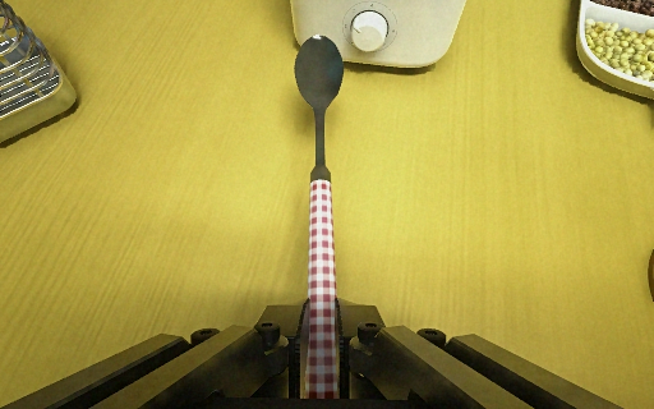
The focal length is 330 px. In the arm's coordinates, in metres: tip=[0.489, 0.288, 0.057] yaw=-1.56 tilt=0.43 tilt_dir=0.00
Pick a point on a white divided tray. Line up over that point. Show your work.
White divided tray: at (629, 21)
Where the gripper would land: (323, 317)
Error right in the image ~ 0.258 m
Error up in the image ~ 0.236 m
Image right, in the arm's axes = (cos(yaw), sin(yaw)) = (cos(-1.56), sin(-1.56)) = (0.011, -1.000)
Image up, in the arm's axes = (-sin(yaw), cos(yaw)) = (1.000, 0.011)
Move = error right * image right + error up * image up = 0.258 * (0.011, -1.000) + 0.236 * (1.000, 0.011) = (0.239, -0.255) m
Goal = tip + move = (0.489, 0.288) + (0.239, -0.255) = (0.728, 0.033) m
Length of the move = sqrt(0.239**2 + (-0.255)**2) = 0.349 m
Already lined up (within 0.02 m)? 0.349 >= 0.02, so no
